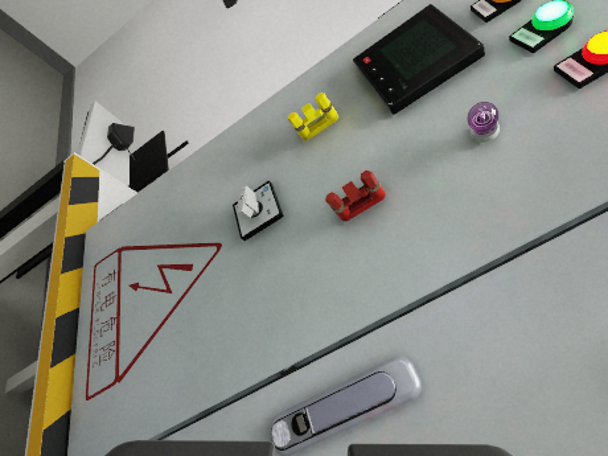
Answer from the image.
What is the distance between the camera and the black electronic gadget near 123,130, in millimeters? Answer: Approx. 1014 millimeters.
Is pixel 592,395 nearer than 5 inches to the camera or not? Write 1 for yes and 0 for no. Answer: 0
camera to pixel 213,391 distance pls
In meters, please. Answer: Approx. 0.322 meters.
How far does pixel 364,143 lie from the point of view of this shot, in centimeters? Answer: Approx. 36.4 centimeters.
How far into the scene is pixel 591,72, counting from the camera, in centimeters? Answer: Approx. 27.8 centimeters.
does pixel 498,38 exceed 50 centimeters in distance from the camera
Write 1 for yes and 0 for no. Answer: 0
